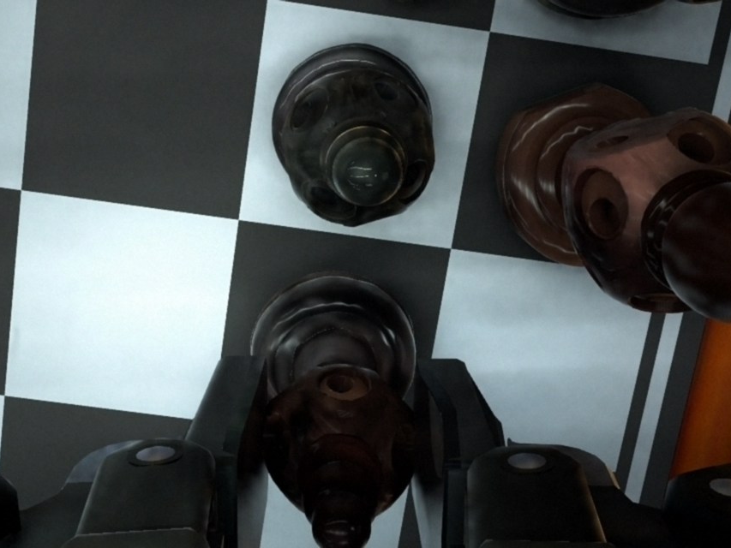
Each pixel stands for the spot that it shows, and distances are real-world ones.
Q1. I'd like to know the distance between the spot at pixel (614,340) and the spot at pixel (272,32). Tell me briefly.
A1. Looks like 8.6 centimetres.

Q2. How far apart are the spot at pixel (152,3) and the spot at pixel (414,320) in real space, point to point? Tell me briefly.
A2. Around 7.4 centimetres, point to point.

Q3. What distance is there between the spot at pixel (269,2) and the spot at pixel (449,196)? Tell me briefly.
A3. About 4.7 centimetres apart.

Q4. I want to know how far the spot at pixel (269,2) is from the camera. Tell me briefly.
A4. Estimated at 18.0 centimetres.

